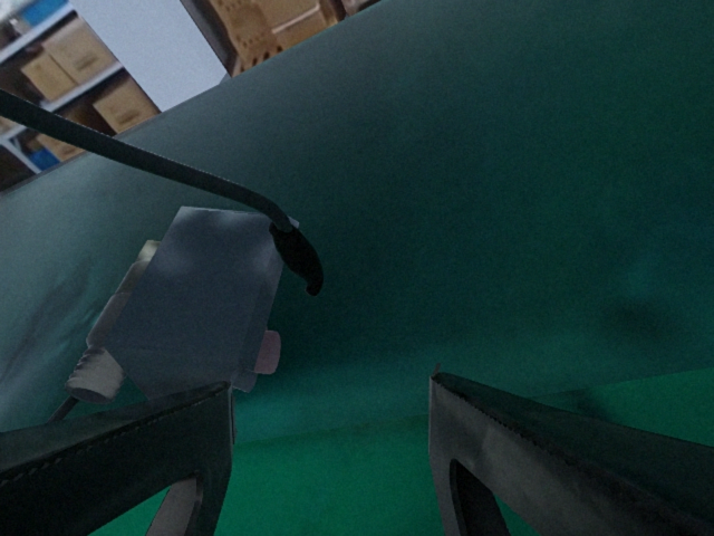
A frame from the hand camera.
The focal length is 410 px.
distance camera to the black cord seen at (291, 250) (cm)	15.6
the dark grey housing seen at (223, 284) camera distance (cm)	18.8
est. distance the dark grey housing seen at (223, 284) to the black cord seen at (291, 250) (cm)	5.0
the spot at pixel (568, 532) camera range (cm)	3.2
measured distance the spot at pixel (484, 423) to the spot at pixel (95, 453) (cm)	4.1
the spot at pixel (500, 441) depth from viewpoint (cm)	4.4
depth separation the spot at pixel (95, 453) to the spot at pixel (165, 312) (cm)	13.8
